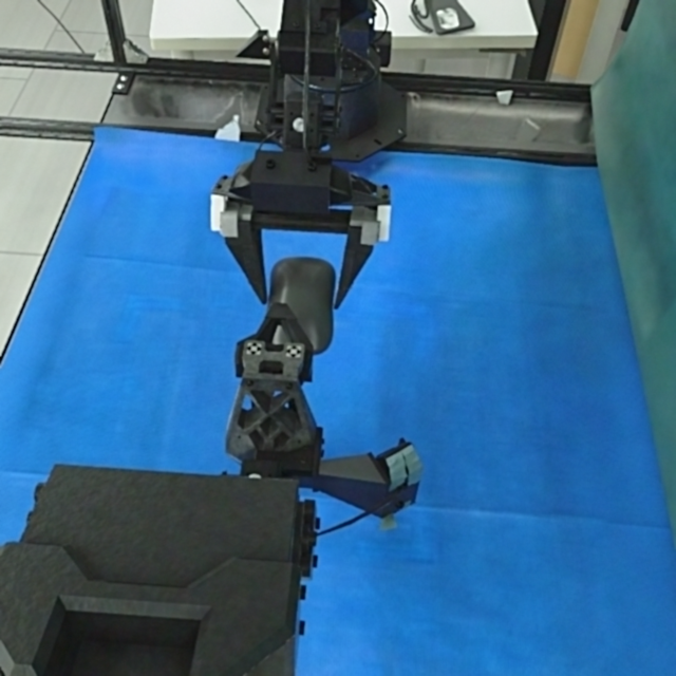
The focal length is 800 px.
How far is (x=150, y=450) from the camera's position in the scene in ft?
2.658

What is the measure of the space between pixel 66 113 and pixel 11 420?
5.735 ft

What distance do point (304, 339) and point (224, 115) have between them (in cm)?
63.4

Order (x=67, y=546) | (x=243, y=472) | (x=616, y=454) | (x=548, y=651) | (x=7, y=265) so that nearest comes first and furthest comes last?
(x=67, y=546) < (x=243, y=472) < (x=548, y=651) < (x=616, y=454) < (x=7, y=265)

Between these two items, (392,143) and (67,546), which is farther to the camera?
(392,143)

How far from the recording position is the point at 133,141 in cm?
109.8

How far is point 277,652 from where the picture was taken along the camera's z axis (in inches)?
9.57

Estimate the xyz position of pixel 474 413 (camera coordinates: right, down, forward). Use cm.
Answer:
(14.5, 8.0, 84.8)

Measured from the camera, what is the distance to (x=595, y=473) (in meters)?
0.807

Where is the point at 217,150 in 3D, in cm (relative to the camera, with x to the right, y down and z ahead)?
(-16.5, -25.6, 109.7)

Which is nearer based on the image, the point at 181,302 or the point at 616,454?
the point at 616,454

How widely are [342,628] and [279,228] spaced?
1.158 feet

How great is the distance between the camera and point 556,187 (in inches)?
42.44

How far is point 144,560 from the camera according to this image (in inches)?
10.10

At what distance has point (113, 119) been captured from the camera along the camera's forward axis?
1.147 metres

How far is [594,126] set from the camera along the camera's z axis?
112.7 cm

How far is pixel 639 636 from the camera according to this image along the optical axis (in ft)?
2.318

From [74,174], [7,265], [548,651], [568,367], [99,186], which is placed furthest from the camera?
[74,174]

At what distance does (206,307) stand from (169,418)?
15.4 cm

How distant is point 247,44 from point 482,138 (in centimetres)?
39.0

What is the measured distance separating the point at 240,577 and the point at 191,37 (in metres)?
1.224

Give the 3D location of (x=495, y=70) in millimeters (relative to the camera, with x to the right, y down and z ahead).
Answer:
(281, -476, 1425)

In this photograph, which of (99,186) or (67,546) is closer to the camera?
(67,546)
